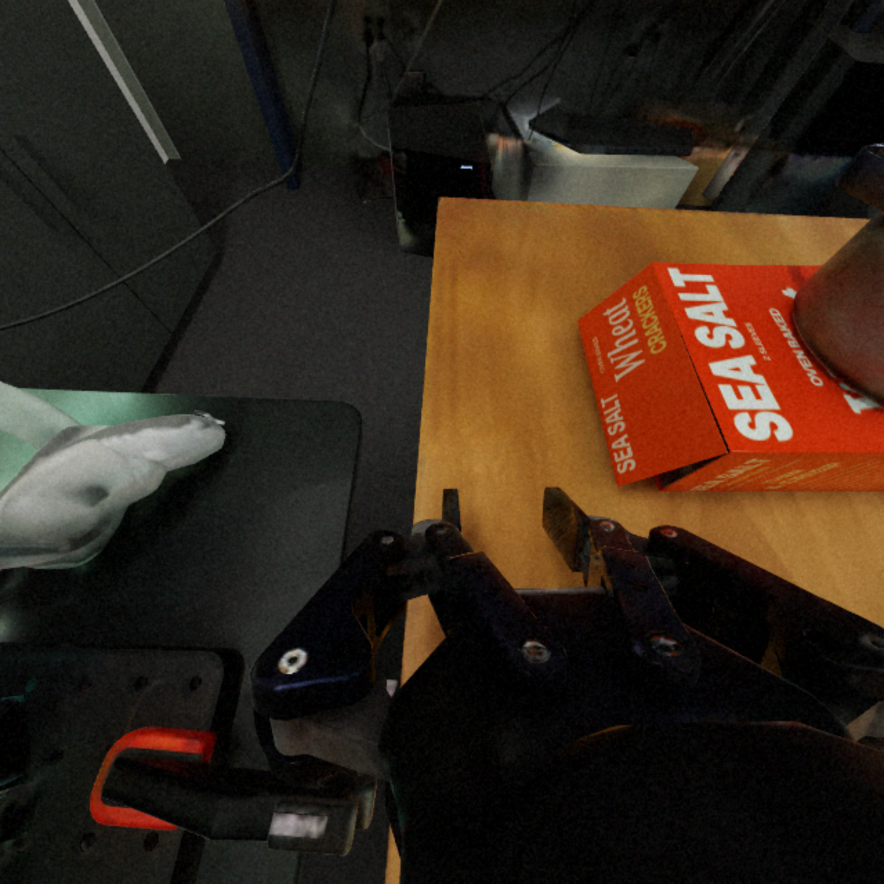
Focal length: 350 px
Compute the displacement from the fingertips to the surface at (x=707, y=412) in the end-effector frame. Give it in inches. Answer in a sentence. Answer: Relative to the gripper's fingertips, the surface at (x=707, y=412) is positioned 4.2 inches right, 1.6 inches up and 0.6 inches forward.
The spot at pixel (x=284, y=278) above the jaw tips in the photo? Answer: Yes.
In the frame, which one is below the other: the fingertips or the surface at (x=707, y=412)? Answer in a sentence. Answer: The fingertips appear below the surface at (x=707, y=412) in the frame.
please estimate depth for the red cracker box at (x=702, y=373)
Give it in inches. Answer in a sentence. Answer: The red cracker box lies at roughly 7.2 inches from the camera.
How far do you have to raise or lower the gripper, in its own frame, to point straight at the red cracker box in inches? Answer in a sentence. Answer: The TCP, moving up or down in the tool frame to center on the red cracker box, needs to go 2.3 inches up.
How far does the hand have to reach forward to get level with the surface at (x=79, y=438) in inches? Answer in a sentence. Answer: Along the tool axis, the surface at (x=79, y=438) sits beyond the tool tip by 0.9 inches.
